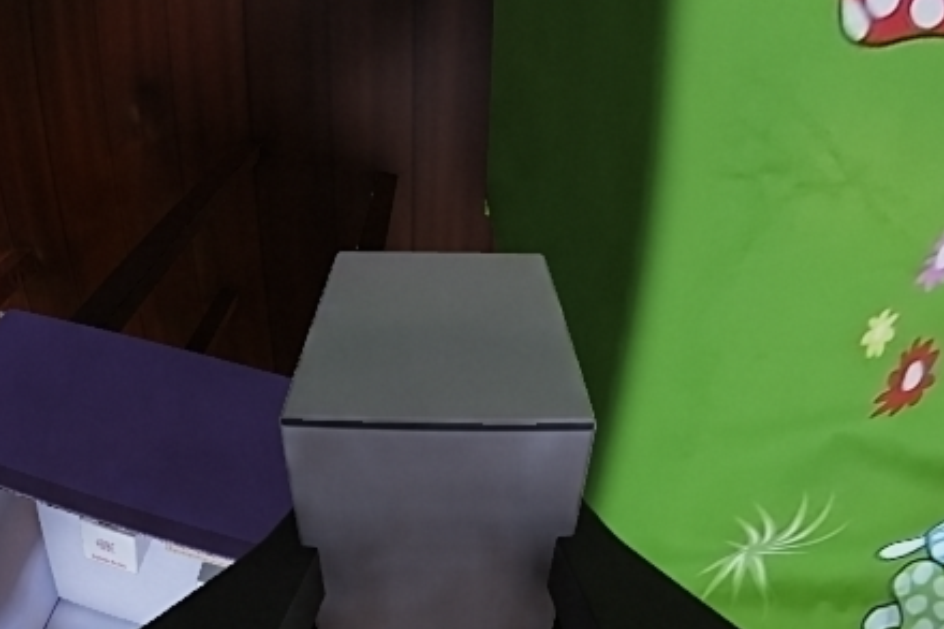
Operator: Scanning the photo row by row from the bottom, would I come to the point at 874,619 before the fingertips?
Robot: Yes.
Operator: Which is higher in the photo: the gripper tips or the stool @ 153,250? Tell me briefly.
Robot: The stool @ 153,250 is higher in the photo.
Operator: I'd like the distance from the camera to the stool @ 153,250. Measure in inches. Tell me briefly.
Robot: Roughly 19.6 inches.
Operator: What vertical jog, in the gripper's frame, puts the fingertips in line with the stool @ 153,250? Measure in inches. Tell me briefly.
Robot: It's 4.9 inches down in the gripper's frame.
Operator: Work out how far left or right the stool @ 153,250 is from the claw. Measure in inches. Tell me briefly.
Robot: 9.0 inches to the left or so.
